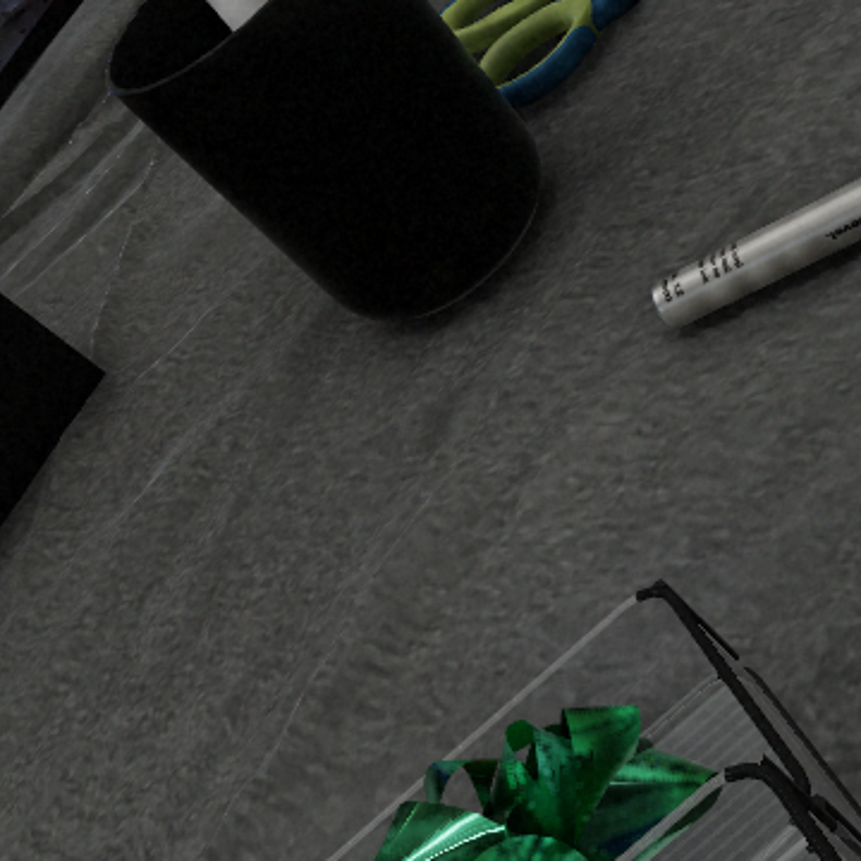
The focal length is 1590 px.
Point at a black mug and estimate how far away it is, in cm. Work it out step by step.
Location: (336, 173)
Opposite edges: (244, 216), (437, 10)
Size in the image = √((437 - 244)² + (216 - 10)²) = 282 px
Physical size ≈ 7.8 cm
Distance from the camera = focal length · physical size / size in the image = 1590 · 7.8 / 282 = 44.0 cm
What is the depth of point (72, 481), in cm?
53.7
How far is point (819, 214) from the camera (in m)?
0.369
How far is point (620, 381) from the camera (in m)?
0.394
